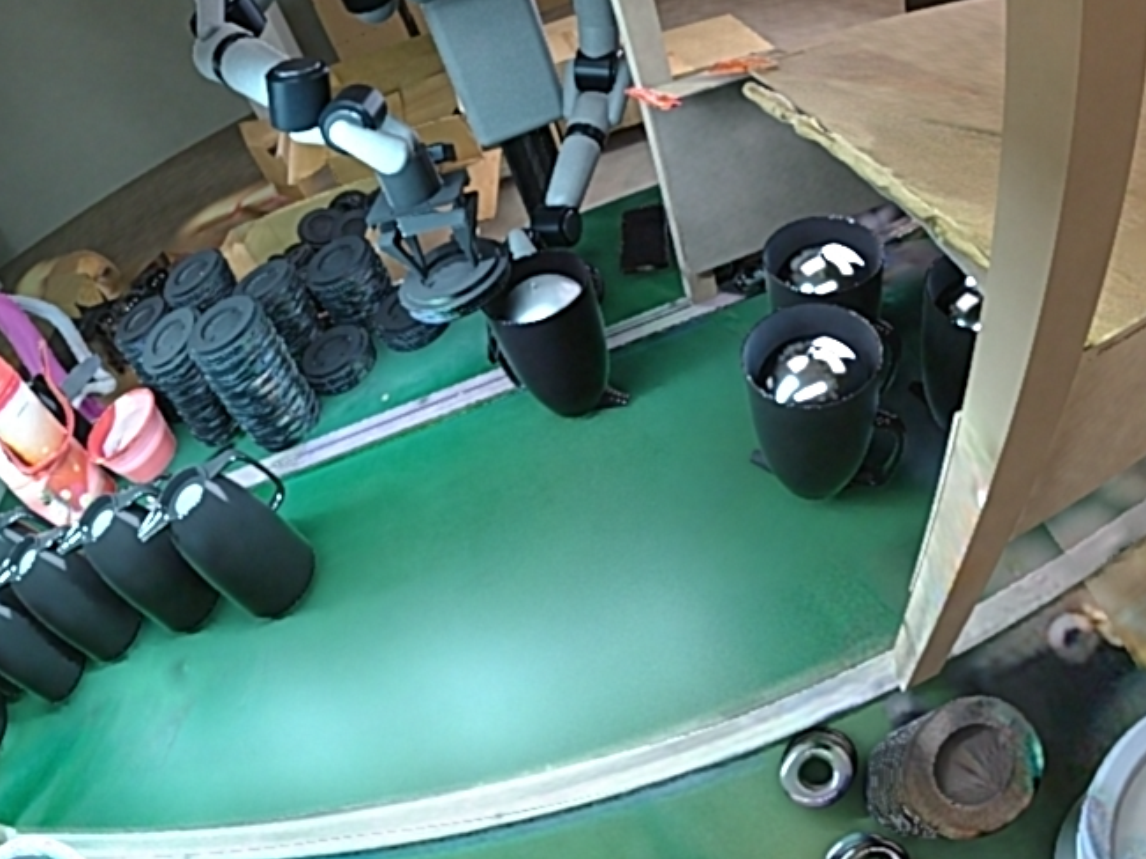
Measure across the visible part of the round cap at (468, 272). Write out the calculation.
Real size ≈ 12.3 cm
Endpoints: (405, 304), (507, 253)
Size in pixels = √((507 − 405)² + (304 − 253)²) = 114 px
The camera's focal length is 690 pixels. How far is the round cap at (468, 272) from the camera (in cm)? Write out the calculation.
Depth = focal length × real size / size in pixels = 690 × 12.3 / 114 = 74.4 cm
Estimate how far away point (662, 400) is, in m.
0.845
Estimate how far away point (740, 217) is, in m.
0.845
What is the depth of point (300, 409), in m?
0.976
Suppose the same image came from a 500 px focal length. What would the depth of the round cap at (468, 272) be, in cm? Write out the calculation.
Depth = focal length × real size / size in pixels = 500 × 12.3 / 114 = 53.9 cm
